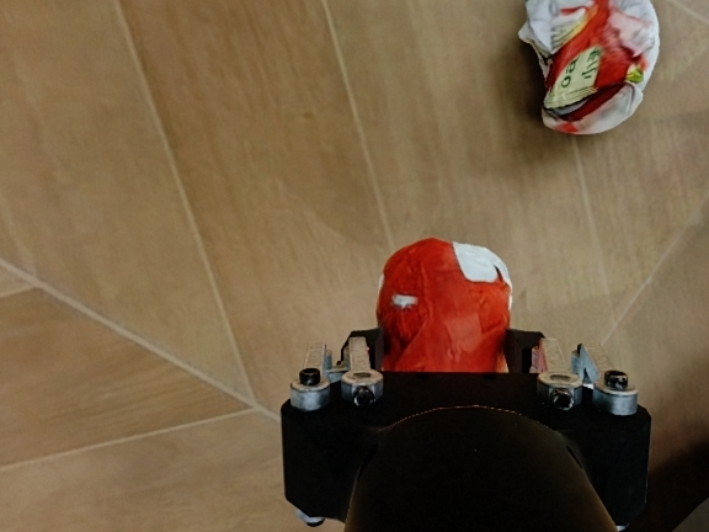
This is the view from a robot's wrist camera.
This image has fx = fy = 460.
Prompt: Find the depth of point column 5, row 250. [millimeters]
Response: 387 mm

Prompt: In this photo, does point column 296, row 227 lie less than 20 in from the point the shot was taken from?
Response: Yes

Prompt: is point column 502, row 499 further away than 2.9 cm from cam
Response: Yes

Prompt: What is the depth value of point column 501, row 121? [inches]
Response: 12.1 in

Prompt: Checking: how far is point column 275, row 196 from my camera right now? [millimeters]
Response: 343 mm

